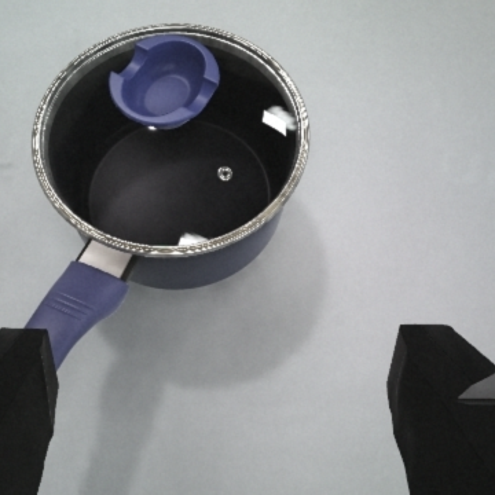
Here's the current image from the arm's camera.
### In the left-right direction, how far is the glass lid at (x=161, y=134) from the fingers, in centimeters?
Maybe 2.8 centimeters left.

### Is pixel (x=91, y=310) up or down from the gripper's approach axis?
Move the gripper down.

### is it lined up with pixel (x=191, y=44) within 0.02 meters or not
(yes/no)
No.

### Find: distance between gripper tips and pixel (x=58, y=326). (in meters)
Estimated at 0.151 meters.

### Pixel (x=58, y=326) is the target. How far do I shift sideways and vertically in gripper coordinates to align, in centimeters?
Move 7.7 centimeters left and 7.7 centimeters down.

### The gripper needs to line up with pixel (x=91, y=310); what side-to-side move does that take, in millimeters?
63 millimeters left, roughly.

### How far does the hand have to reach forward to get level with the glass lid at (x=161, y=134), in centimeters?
Still 18.9 centimeters.

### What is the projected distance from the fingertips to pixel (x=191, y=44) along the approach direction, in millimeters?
Still 203 millimeters.

